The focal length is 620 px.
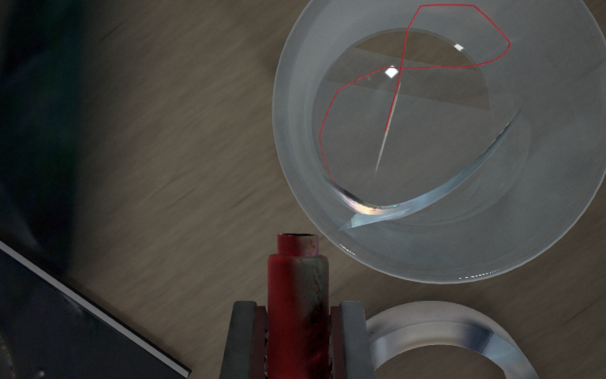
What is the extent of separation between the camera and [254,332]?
0.137 metres

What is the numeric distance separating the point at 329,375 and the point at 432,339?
13.7cm

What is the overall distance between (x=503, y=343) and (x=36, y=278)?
209 mm

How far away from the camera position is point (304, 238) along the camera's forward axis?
14.4 cm

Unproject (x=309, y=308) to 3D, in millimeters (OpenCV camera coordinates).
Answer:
(2, 27, 142)

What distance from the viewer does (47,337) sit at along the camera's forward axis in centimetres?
28.6

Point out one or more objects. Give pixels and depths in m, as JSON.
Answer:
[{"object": "tape roll", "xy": [409, 324], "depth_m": 0.270}]

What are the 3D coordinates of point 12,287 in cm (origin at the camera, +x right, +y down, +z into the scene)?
(-13.1, 4.4, 28.2)

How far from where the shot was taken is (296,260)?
142 mm

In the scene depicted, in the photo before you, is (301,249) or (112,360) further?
(112,360)

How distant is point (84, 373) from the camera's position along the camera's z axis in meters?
0.289

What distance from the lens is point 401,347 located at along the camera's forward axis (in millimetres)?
272

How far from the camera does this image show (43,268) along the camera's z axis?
0.290 m

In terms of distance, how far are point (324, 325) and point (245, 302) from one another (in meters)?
0.019

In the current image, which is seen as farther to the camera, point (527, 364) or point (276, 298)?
point (527, 364)

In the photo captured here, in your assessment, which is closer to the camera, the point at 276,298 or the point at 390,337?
the point at 276,298

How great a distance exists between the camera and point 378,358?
27.3cm
